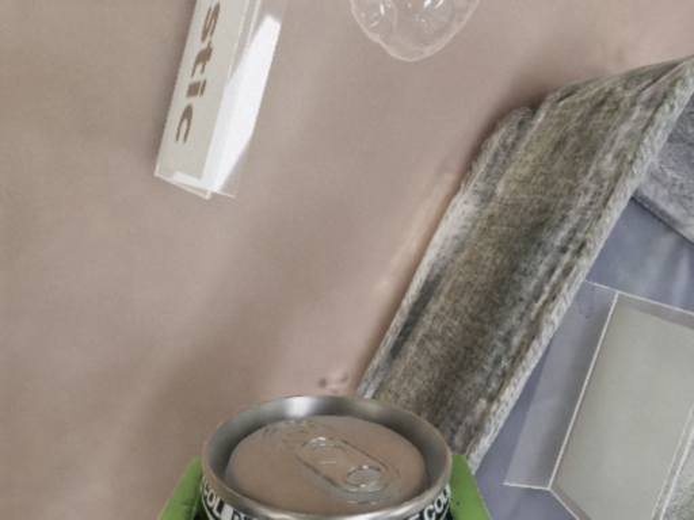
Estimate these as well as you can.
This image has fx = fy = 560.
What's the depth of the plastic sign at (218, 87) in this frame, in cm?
16.7 centimetres

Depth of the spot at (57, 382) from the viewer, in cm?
22.9 centimetres

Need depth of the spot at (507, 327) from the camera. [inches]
8.4 inches

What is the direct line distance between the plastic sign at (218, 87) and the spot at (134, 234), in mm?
88 millimetres

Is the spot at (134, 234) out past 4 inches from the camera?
Yes

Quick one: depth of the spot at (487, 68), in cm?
27.0 centimetres

